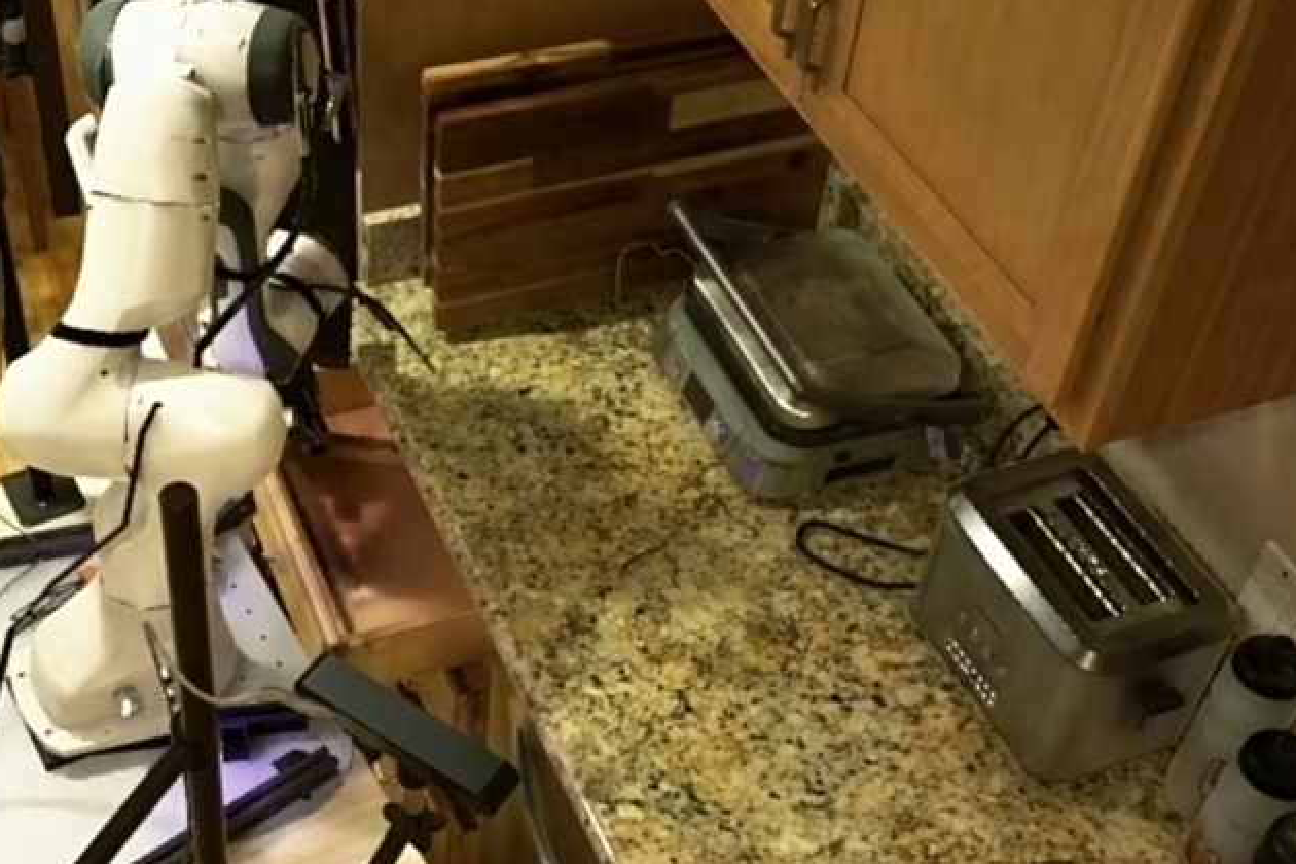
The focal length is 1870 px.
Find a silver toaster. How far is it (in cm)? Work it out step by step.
Position in the image: (1101, 686)
Endpoints: (952, 483), (1176, 740)
Apparent size = sqrt((1176 - 952)^2 + (740 - 483)^2) = 341 px
True size ≈ 33.1 cm
Distance from the camera = focal length * true size / apparent size = 1870 * 33.1 / 341 = 181.5 cm
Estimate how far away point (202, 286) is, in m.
1.610
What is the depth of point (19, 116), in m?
3.547
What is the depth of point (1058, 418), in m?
1.511
